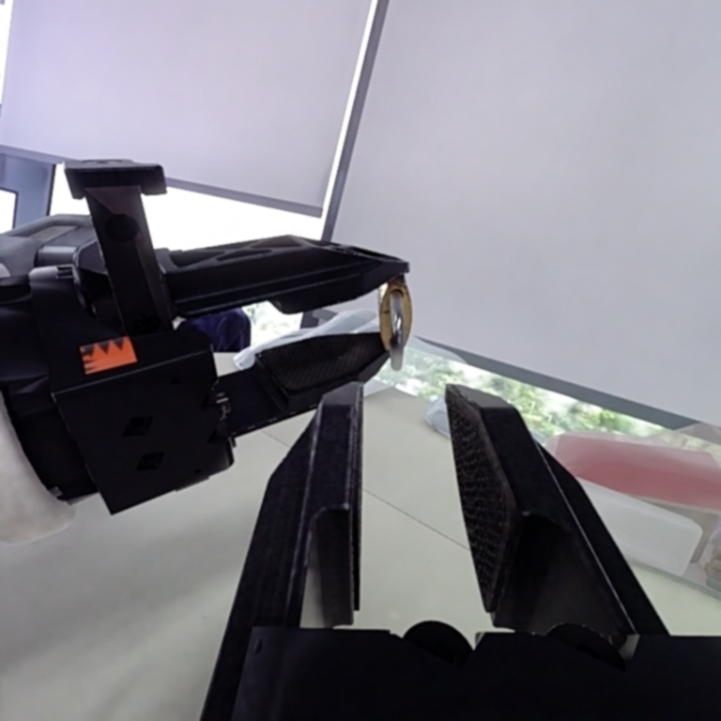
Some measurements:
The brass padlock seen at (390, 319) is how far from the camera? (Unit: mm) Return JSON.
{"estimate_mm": 137}
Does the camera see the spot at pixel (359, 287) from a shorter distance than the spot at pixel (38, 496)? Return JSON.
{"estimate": false}
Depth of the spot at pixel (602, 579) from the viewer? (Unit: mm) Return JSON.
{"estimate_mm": 48}
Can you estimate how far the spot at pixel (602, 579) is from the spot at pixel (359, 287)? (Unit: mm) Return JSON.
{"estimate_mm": 89}
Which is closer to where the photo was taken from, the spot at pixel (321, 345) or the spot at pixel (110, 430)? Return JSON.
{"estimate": "spot at pixel (110, 430)"}
